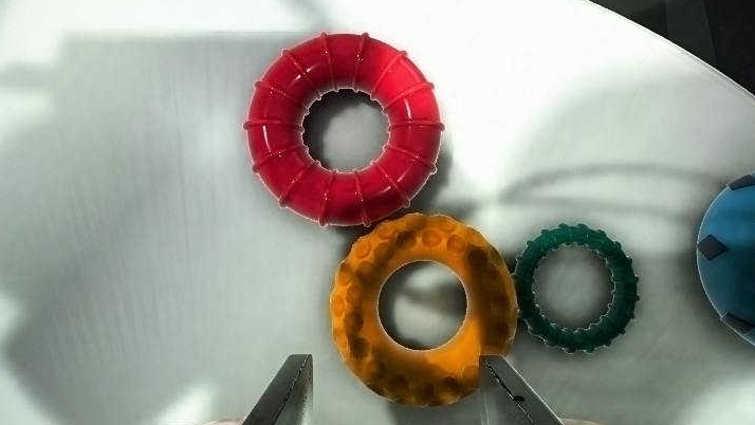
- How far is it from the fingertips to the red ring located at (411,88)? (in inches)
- That's about 4.5 inches.
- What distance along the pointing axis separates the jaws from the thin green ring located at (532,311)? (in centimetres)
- Roughly 5.7 centimetres ahead of the tips.
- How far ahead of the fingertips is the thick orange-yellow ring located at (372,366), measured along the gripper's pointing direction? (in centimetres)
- Around 4.5 centimetres forward.
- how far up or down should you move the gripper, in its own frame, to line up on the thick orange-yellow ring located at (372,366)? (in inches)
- The gripper should go 0.6 inches down.
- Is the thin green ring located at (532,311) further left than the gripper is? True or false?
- false
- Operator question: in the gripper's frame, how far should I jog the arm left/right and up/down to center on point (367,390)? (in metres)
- Move 0.011 metres to the left and 0.037 metres down.
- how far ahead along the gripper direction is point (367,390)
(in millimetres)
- Still 66 millimetres.
